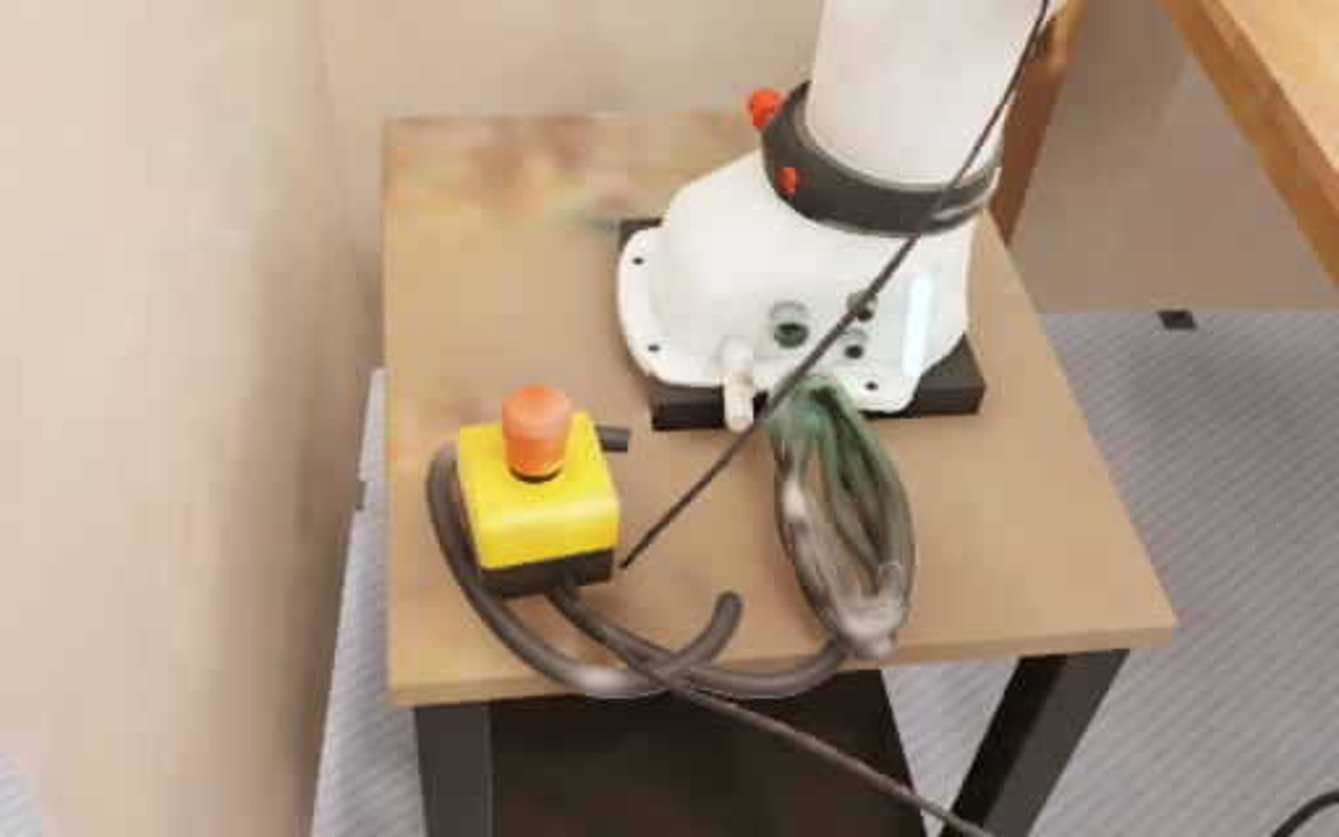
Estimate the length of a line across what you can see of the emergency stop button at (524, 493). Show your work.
Physical size ≈ 7.8 cm
Opposite edges: (463, 508), (609, 474)
Size in the image = sqrt((609 - 463)^2 + (508 - 474)^2) = 150 px
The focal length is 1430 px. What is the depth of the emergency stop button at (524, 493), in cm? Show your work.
Depth = focal length * physical size / size in the image = 1430 * 7.8 / 150 = 74.4 cm
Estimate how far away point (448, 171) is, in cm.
100.8
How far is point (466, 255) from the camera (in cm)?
94.9
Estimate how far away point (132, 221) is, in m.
0.693
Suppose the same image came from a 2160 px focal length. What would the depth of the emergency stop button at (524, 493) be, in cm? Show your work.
Depth = focal length * physical size / size in the image = 2160 * 7.8 / 150 = 112.3 cm
